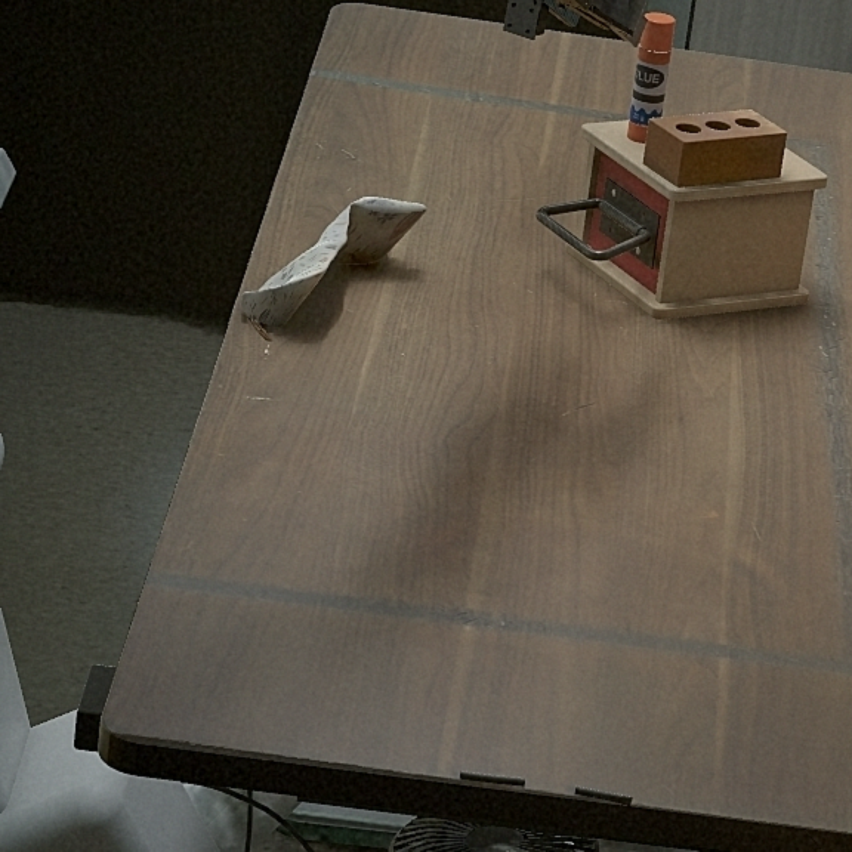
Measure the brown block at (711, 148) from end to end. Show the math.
True span ~ 11.4 cm
Edges: (643, 155), (785, 142)
Span in pixels = sqrt((785 - 643)**2 + (155 - 142)**2) = 143 px
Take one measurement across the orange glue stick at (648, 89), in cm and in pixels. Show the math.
True span ~ 7.8 cm
Edges: (641, 143), (654, 51)
Span in pixels = sqrt((654 - 641)**2 + (143 - 51)**2) = 93 px
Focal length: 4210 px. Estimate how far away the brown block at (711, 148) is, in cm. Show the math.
Depth = focal length * true span / span in pixels = 4210 * 11.4 / 143 = 335.6 cm
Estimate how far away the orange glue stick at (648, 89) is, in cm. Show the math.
Depth = focal length * true span / span in pixels = 4210 * 7.8 / 93 = 353.1 cm
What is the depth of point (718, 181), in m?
3.343
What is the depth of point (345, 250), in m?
3.358
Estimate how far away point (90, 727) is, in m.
2.721
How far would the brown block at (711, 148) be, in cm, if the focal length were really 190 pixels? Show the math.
Depth = focal length * true span / span in pixels = 190 * 11.4 / 143 = 15.1 cm
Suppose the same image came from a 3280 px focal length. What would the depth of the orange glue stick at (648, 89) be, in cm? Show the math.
Depth = focal length * true span / span in pixels = 3280 * 7.8 / 93 = 275.1 cm
